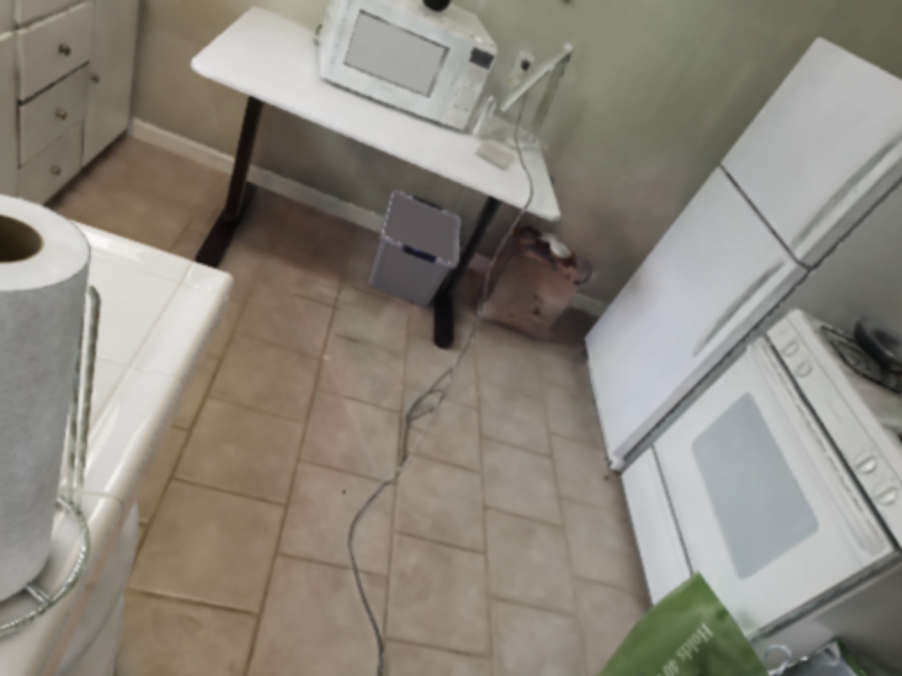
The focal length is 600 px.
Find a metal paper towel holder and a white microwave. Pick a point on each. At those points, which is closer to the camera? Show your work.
Metal paper towel holder: pixel (86, 408), depth ~ 41.8 cm
White microwave: pixel (433, 54), depth ~ 194.7 cm
Comparison: 41.8 < 194.7
Closer: metal paper towel holder
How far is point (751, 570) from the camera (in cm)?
160.7
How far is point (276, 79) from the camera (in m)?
1.822
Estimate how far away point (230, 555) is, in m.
1.477
